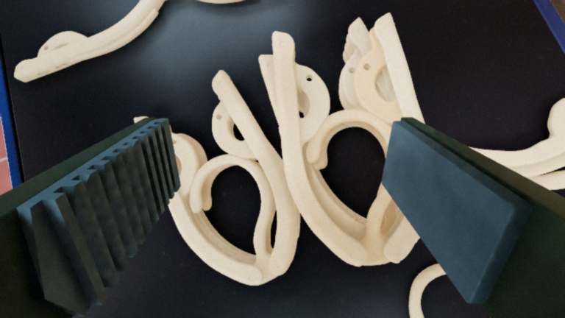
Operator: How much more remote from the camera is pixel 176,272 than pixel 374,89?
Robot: From the viewpoint, pixel 176,272 is farther than pixel 374,89 by approximately 33 mm.
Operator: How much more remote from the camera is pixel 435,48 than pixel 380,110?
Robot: From the viewpoint, pixel 435,48 is farther than pixel 380,110 by approximately 42 mm.
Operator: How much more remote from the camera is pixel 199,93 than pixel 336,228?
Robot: From the viewpoint, pixel 199,93 is farther than pixel 336,228 by approximately 63 mm.
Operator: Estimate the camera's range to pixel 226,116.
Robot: The range from the camera to pixel 226,116 is 164 mm.
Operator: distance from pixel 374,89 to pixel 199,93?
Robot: Going straight from pixel 374,89 to pixel 199,93 covers 121 mm.
